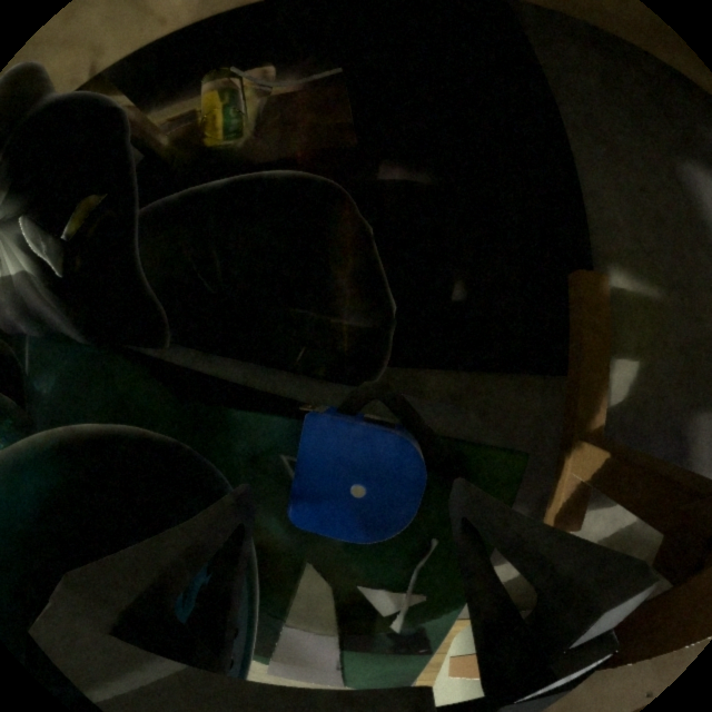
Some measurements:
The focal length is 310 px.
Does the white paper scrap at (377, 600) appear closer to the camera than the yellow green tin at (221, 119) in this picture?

yes

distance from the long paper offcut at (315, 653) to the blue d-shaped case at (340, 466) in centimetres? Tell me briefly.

The distance is about 17.8 cm.

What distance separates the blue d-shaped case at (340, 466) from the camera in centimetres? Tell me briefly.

12.9 cm, roughly.

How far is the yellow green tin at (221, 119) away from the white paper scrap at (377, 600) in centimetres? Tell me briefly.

My estimate is 53.1 cm.

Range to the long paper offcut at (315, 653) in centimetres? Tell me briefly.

I'd estimate 15.7 cm.

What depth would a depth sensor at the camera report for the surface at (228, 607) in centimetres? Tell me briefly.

Roughly 7.0 cm.

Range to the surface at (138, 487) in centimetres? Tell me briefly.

I'd estimate 7.6 cm.

